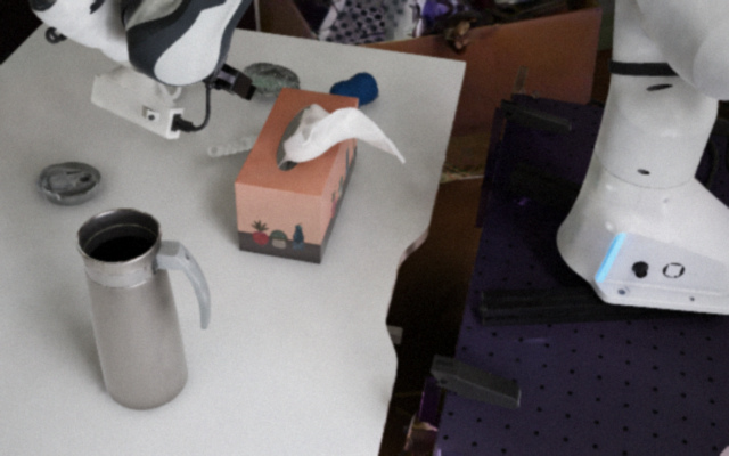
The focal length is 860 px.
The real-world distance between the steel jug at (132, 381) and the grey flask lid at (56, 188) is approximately 42.3 centimetres.
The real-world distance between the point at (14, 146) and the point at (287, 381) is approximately 63.4 centimetres.
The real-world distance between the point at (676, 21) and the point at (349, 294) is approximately 55.9 centimetres.
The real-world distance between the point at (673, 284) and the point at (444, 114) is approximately 58.6 centimetres.
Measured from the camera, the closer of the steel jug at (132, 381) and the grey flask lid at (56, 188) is the steel jug.
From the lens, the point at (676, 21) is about 74.4 centimetres away.
